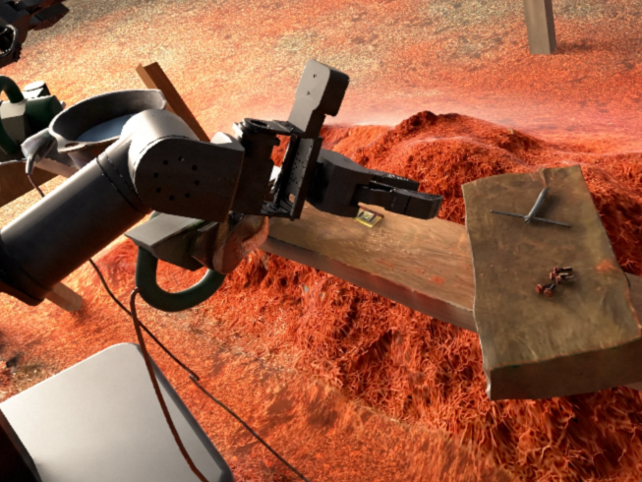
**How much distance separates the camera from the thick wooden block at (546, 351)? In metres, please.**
0.90

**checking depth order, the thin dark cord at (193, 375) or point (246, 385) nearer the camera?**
thin dark cord at (193, 375)

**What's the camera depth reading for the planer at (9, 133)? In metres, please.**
1.79

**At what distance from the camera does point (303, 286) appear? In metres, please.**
2.23

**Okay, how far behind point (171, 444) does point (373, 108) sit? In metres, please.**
1.39

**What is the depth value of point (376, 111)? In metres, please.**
2.88

